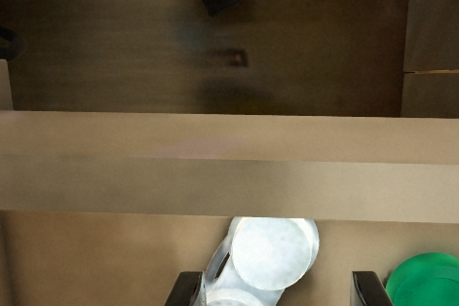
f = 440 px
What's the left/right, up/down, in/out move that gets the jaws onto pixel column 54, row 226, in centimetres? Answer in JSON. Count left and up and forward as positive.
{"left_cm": 8.1, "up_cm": 0.8, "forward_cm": 3.7}

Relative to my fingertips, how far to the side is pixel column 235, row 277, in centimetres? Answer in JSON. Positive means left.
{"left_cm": 1.4}

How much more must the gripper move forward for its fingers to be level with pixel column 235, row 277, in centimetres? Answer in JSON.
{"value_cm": 2.7}

